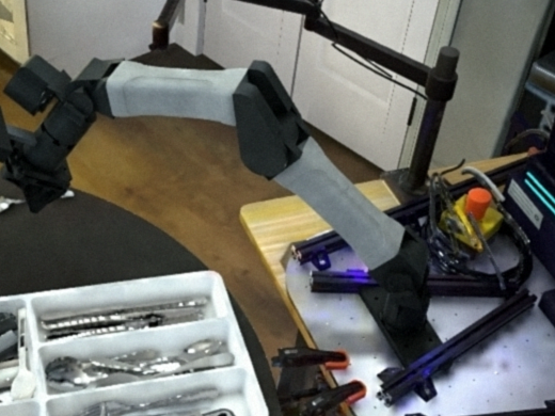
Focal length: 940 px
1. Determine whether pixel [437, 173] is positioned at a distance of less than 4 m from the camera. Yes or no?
Yes.
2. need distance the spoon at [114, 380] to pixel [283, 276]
~0.33 m.
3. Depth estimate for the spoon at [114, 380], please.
~1.28 m.
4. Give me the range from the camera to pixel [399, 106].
~2.79 m.
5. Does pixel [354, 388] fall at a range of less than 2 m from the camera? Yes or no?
Yes.
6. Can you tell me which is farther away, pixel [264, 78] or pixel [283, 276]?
Pixel [283, 276].
